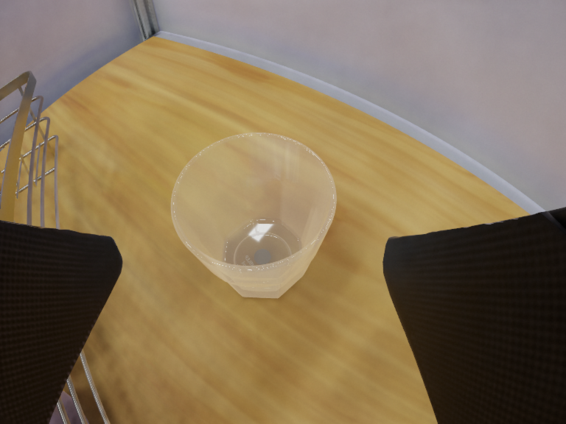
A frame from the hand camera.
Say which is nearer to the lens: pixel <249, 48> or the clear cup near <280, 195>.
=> the clear cup near <280, 195>
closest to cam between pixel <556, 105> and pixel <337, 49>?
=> pixel <556, 105>
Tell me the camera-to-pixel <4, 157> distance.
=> 0.292 meters
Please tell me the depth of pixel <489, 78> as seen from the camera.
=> 0.217 meters
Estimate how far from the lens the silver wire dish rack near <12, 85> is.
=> 0.200 meters
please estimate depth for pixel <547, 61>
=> 0.160 meters
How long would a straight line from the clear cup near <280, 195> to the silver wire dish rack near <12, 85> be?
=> 0.322 meters
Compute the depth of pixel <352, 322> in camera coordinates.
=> 0.195 meters
